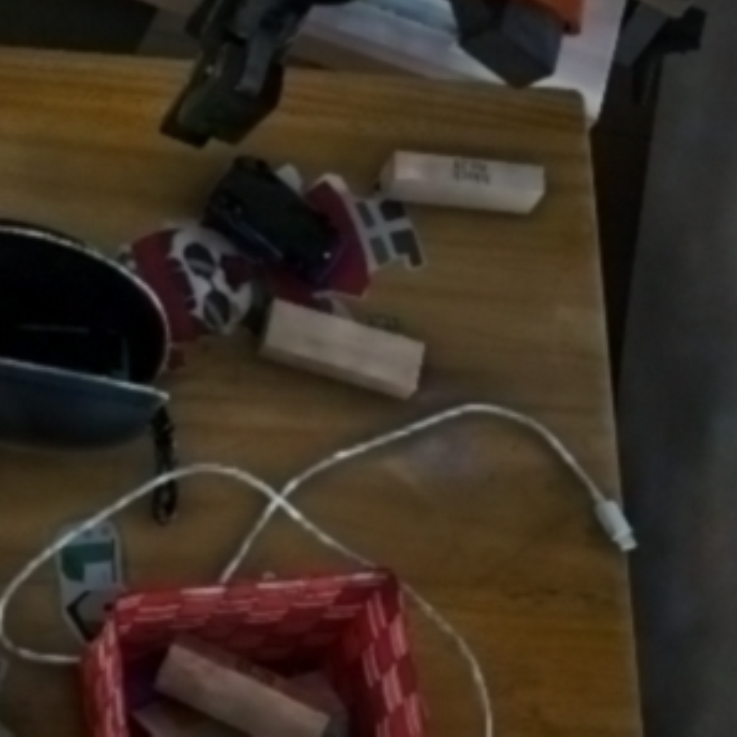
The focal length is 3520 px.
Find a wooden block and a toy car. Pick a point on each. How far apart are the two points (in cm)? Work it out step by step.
Wooden block: pixel (284, 703), depth ≈ 152.4 cm
Toy car: pixel (318, 241), depth ≈ 167.3 cm
Gap across the image ≈ 19.7 cm
Depth gap = 167.3 − 152.4 = 14.9 cm
Distance = √(gap across the image² + depth gap²) = √(19.7² + 14.9²) = 24.7 cm
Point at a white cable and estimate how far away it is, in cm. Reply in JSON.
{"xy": [606, 509], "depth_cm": 164.8}
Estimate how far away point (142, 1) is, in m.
2.059
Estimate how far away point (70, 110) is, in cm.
168.9
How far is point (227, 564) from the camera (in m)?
1.608
